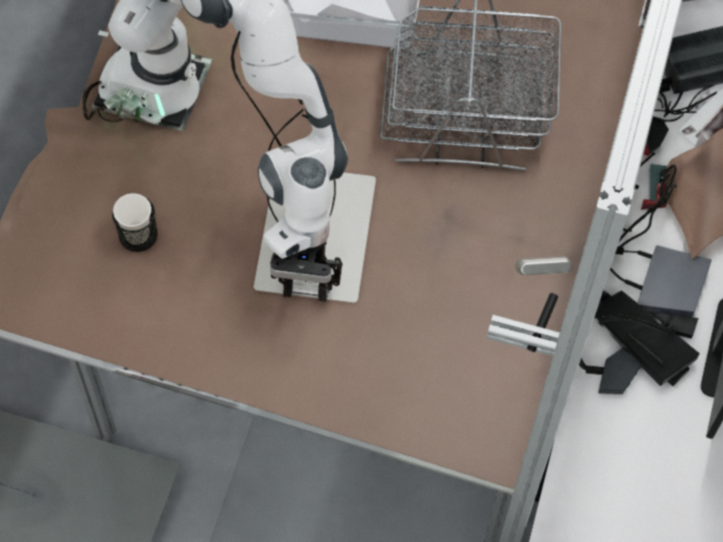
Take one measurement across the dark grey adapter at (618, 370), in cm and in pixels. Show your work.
True size: about 10.0 cm
Edges: (602, 394), (629, 355)
Size in pixels = sqrt((629 - 602)^2 + (394 - 355)^2) = 47 px
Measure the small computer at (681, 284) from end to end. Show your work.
True size: about 11.6 cm
Edges: (646, 274), (701, 291)
Size in pixels = sqrt((701 - 646)^2 + (291 - 274)^2) = 58 px
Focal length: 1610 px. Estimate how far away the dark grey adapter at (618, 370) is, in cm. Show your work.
Distance = focal length * true size / size in pixels = 1610 * 10.0 / 47 = 342.6 cm
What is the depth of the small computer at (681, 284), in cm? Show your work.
Distance = focal length * true size / size in pixels = 1610 * 11.6 / 58 = 322.0 cm
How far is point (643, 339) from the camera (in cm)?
325.6
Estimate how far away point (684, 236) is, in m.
3.375
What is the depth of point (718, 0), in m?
3.698
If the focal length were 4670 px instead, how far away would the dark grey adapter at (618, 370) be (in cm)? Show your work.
Distance = focal length * true size / size in pixels = 4670 * 10.0 / 47 = 993.6 cm
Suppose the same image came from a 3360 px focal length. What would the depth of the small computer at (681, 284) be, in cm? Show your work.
Distance = focal length * true size / size in pixels = 3360 * 11.6 / 58 = 672.0 cm
